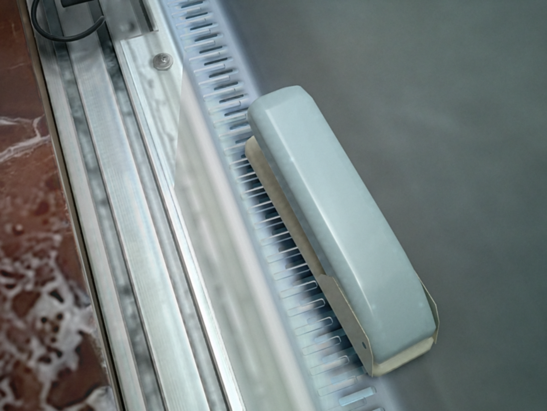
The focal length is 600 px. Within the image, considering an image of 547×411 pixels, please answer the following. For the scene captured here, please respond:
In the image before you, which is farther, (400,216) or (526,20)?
(526,20)

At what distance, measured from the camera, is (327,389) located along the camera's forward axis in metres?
0.30

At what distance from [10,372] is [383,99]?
0.27 metres

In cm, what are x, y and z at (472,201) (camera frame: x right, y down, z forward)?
(11.9, -0.2, 35.8)

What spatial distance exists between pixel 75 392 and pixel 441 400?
18.6 centimetres

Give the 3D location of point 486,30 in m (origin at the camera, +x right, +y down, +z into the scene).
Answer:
(0.150, -0.124, 0.423)

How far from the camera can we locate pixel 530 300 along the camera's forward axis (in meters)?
0.33

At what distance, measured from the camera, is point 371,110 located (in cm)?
38.7

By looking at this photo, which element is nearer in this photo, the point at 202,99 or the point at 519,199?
the point at 519,199

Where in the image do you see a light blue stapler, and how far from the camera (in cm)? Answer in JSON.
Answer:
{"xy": [366, 244], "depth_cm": 29.0}

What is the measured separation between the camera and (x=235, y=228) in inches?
13.60

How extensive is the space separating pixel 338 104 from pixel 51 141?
18.3cm

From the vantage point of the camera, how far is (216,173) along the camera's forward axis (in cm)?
36.2

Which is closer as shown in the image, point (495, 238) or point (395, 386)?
point (395, 386)

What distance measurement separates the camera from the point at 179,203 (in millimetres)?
352

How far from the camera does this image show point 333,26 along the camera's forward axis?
42.1 cm

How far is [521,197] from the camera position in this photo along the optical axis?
1.182 feet

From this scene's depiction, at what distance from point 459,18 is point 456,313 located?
22.0cm
